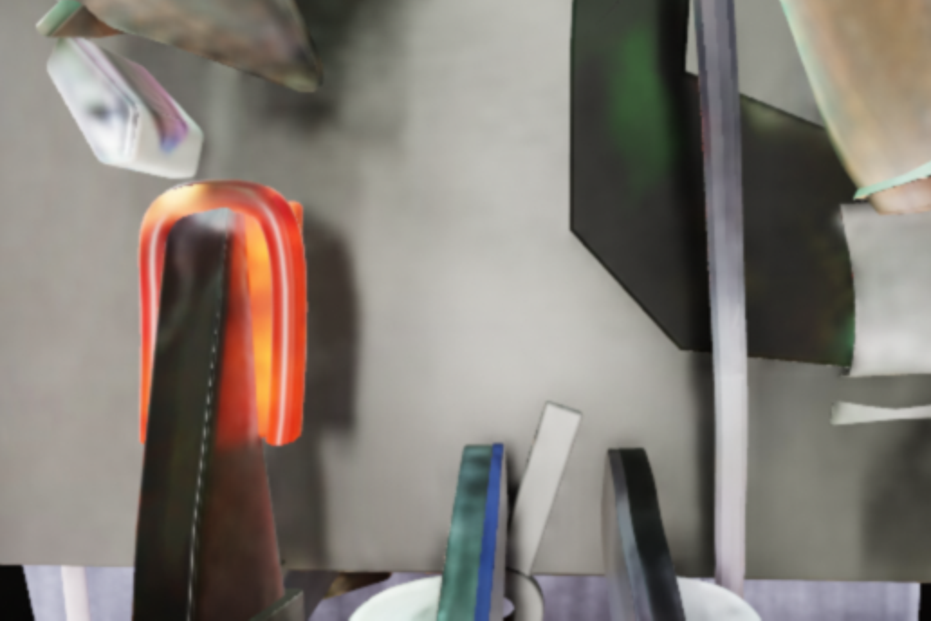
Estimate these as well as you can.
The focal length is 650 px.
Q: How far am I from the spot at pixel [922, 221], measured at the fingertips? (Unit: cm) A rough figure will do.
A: around 8 centimetres
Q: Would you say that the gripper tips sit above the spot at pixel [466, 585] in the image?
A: yes
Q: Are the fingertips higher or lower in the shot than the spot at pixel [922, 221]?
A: lower
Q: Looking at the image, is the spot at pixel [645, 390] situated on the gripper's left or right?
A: right
